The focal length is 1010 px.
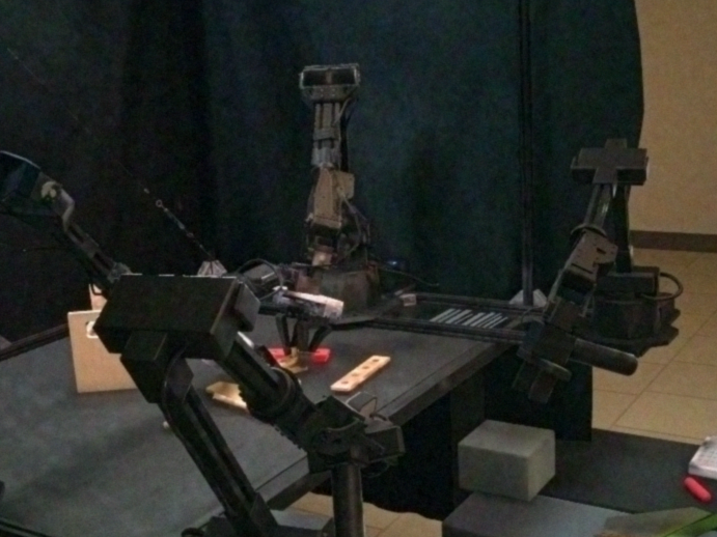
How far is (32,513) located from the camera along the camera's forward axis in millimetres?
1165

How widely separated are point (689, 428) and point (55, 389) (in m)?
2.230

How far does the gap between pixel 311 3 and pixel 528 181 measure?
562 mm

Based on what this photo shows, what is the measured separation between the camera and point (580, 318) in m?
1.207

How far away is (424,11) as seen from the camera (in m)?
1.844

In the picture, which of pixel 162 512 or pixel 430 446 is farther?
pixel 430 446

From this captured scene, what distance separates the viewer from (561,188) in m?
1.801

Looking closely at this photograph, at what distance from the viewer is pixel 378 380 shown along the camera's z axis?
154.2cm

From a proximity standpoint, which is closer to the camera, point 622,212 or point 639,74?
point 622,212

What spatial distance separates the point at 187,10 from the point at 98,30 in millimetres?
234

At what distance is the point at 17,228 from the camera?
1785 mm

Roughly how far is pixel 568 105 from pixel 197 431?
1237mm

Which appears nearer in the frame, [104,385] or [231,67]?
[104,385]

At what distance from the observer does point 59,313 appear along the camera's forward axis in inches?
74.12

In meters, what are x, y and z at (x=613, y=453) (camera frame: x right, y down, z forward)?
(0.465, 0.338, 1.843)

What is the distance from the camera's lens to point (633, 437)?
6.254 ft

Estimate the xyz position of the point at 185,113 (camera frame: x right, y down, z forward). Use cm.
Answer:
(-36.8, -32.9, 214.0)
